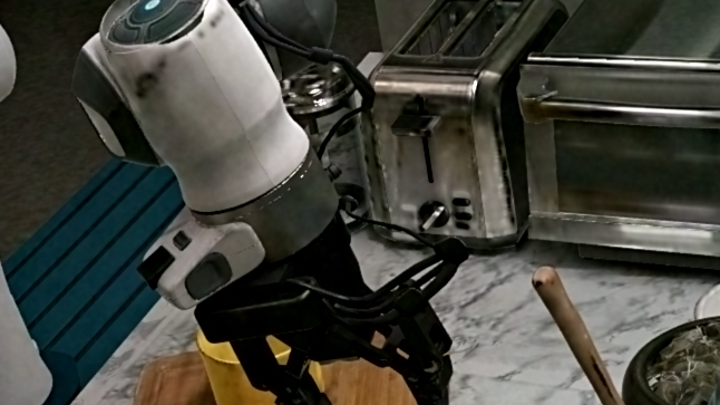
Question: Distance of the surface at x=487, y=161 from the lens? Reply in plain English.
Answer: The camera sees the surface at x=487, y=161 at a depth of 6.2 feet.

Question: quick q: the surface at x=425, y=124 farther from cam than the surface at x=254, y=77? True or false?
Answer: true

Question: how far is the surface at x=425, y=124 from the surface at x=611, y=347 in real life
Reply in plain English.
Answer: The straight-line distance between the surface at x=611, y=347 and the surface at x=425, y=124 is 0.9 feet.

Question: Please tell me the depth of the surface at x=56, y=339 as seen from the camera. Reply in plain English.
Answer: The z-distance from the camera to the surface at x=56, y=339 is 6.7 feet.

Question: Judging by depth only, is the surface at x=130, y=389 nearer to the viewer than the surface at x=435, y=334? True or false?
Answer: false

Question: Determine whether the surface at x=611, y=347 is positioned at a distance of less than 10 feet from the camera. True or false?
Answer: true

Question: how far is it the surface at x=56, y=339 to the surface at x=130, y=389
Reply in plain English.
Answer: The estimated distance from the surface at x=130, y=389 to the surface at x=56, y=339 is 0.9 feet.

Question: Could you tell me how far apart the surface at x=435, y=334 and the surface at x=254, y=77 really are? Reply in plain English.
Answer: Measured point to point, the surface at x=435, y=334 and the surface at x=254, y=77 are 0.7 feet apart.

